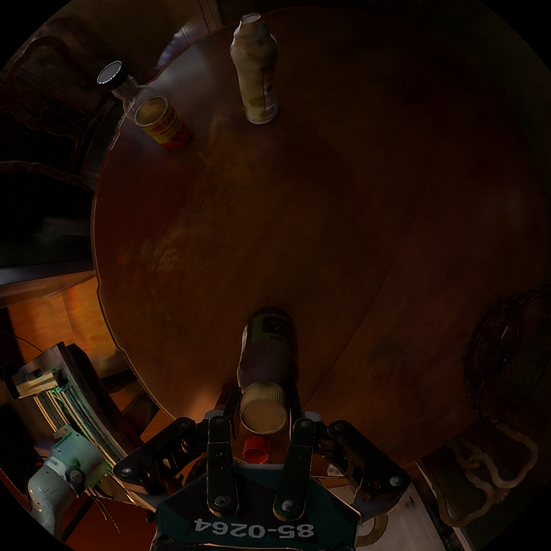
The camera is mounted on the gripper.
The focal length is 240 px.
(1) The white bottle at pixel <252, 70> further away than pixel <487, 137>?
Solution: no
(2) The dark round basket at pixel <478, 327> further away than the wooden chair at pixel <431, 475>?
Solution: no
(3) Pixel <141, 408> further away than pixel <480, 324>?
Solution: yes
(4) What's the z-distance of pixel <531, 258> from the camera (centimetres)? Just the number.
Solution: 34.5
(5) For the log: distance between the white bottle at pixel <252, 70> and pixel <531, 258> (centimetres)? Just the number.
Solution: 72.2
